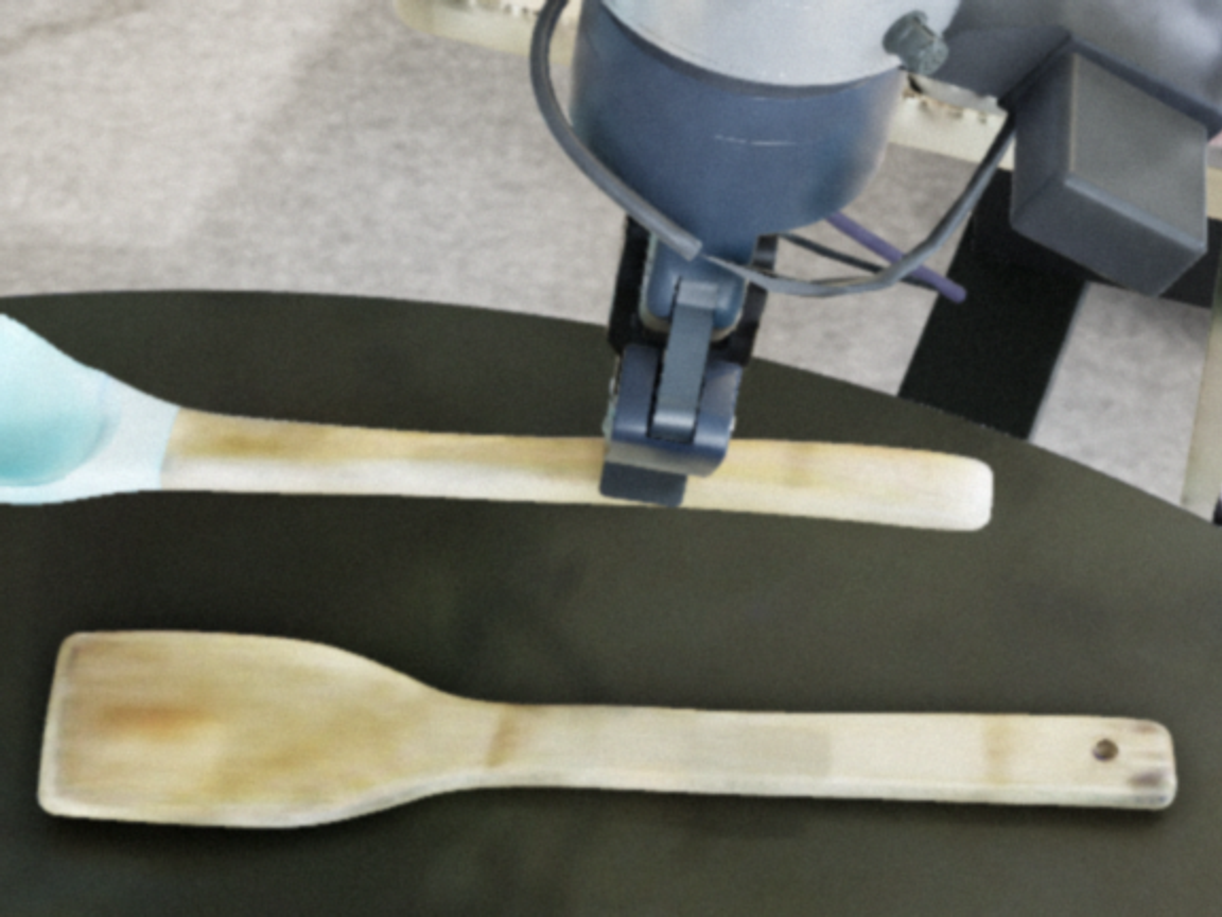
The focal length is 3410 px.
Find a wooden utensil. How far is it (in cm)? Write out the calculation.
Position in the image: (138, 724)
Edges: (46, 722), (1175, 767)
Size in the image = √((1175 - 46)² + (767 - 722)²) = 1130 px
Real size ≈ 29.6 cm
Distance = focal length · real size / size in the image = 3410 · 29.6 / 1130 = 89.3 cm
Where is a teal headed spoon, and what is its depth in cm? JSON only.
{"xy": [117, 440], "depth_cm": 88.2}
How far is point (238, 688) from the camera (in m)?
0.902
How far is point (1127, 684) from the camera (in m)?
0.928
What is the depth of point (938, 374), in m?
1.948
